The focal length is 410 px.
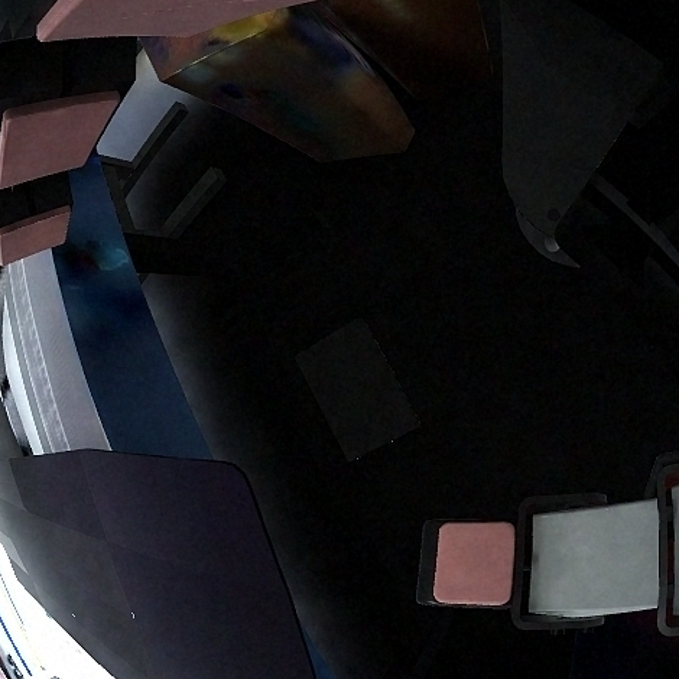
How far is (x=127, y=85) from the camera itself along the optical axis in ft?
0.202

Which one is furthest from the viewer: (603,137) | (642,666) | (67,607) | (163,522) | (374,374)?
(374,374)

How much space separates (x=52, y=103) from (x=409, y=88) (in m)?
0.862

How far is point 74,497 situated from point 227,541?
0.089 meters

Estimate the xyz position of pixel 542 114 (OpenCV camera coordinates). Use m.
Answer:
(0.199, -0.222, 0.324)

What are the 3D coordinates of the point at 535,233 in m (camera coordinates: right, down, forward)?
(0.249, -0.139, 0.468)

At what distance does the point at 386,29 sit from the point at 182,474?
69.5 cm

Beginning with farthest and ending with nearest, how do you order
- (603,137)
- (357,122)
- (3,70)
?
(357,122) → (603,137) → (3,70)

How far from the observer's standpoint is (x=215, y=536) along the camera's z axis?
8.9 cm

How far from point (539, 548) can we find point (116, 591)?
0.507 ft

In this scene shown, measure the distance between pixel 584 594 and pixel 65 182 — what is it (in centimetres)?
17.7

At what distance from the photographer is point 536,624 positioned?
0.075 meters

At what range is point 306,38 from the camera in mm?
462

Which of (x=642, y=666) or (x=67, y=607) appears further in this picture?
(x=642, y=666)

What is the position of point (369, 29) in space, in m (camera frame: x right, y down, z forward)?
(0.055, -0.493, 0.517)

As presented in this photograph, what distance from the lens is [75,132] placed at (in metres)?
0.064

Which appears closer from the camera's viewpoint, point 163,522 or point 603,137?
point 163,522

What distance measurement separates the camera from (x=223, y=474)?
84mm

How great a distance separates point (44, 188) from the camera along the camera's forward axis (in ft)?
0.289

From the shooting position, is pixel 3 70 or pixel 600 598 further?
pixel 600 598

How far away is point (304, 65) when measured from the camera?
49.9 cm

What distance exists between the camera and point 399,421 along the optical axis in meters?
0.811
